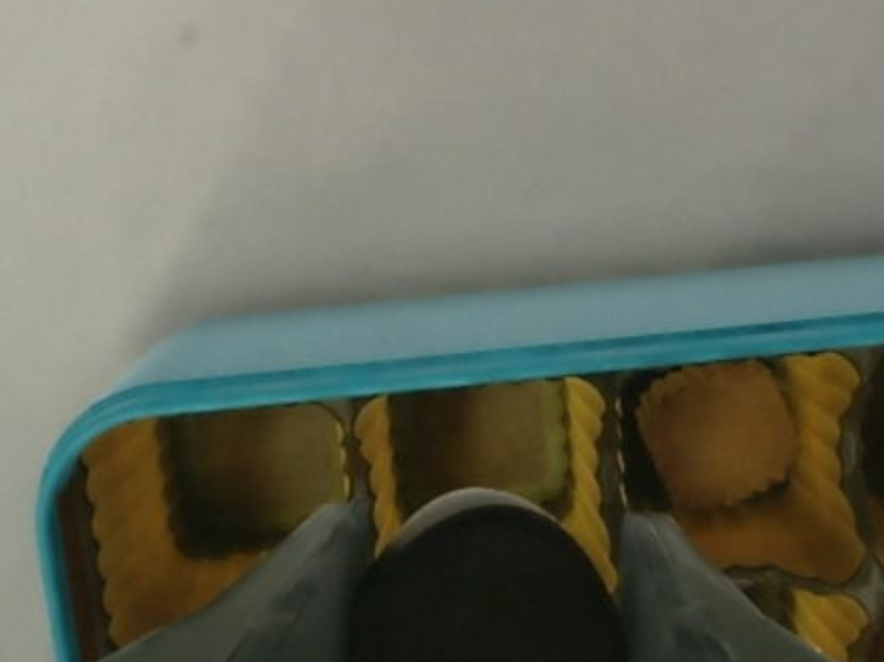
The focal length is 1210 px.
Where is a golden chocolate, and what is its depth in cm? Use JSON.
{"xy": [712, 458], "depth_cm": 23.3}
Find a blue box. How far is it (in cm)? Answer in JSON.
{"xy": [480, 326], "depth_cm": 21.1}
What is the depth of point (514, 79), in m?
0.24
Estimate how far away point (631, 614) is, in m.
0.14
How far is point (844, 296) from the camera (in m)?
0.21
